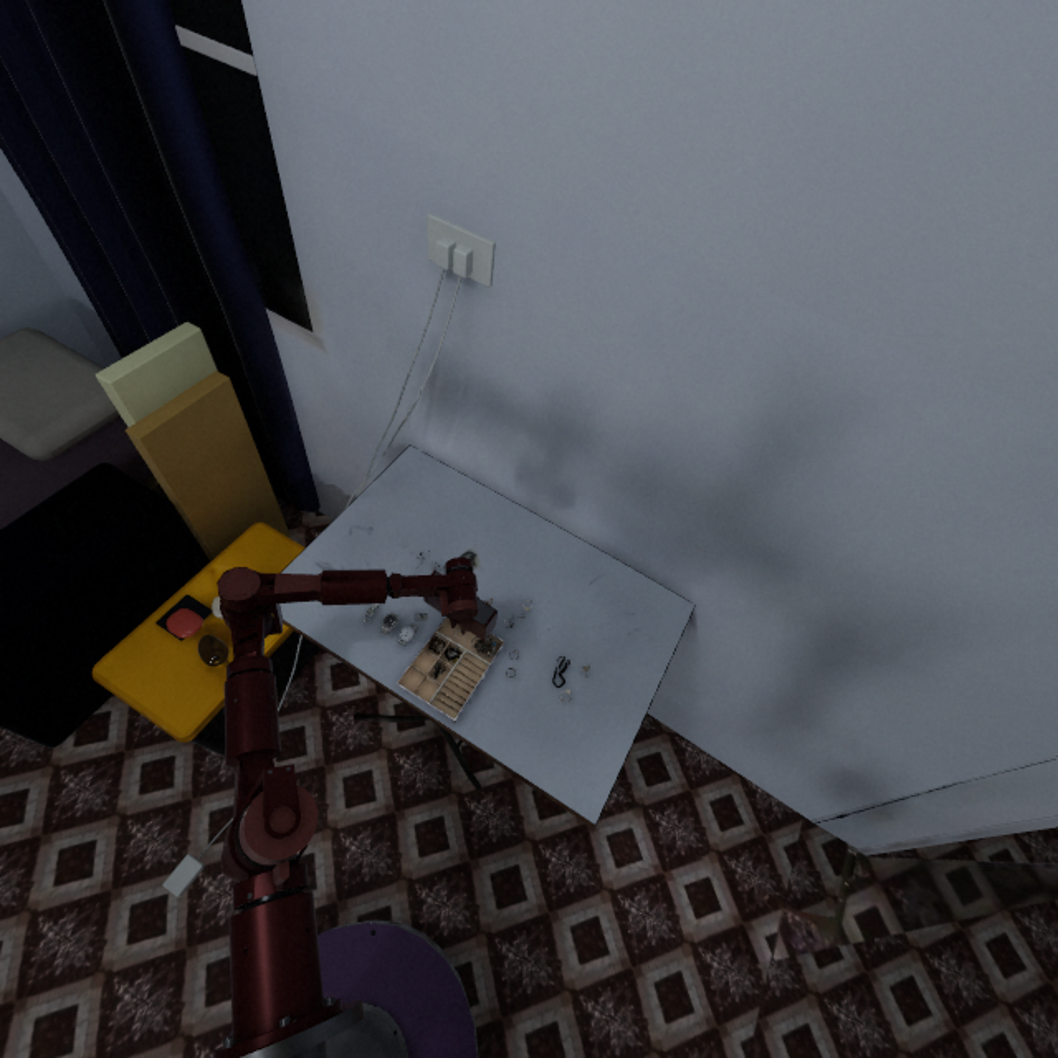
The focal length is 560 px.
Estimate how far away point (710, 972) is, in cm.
163.8
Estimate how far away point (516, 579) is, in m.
1.433
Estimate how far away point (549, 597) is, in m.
1.416
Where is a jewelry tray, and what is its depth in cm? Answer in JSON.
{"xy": [414, 685], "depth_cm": 124.1}
